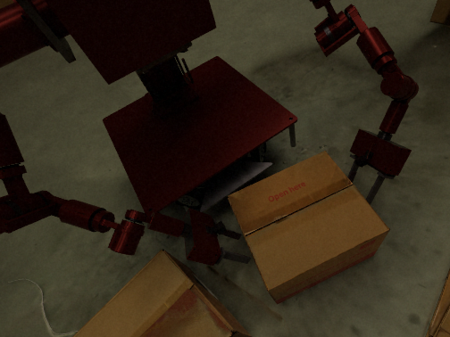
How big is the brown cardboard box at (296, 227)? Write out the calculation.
Physical size ≈ 33.7 cm
Opposite edges: (250, 251), (362, 195)
Size in pixels = √((362 - 250)² + (251 - 195)²) = 125 px
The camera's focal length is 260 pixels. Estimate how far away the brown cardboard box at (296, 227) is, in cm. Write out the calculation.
Distance from the camera = focal length · physical size / size in pixels = 260 · 33.7 / 125 = 70.1 cm
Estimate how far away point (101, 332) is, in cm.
64.5
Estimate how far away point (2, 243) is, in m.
1.14
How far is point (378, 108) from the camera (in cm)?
115.8
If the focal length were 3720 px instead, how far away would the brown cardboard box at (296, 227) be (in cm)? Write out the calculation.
Distance from the camera = focal length · physical size / size in pixels = 3720 · 33.7 / 125 = 1002.9 cm
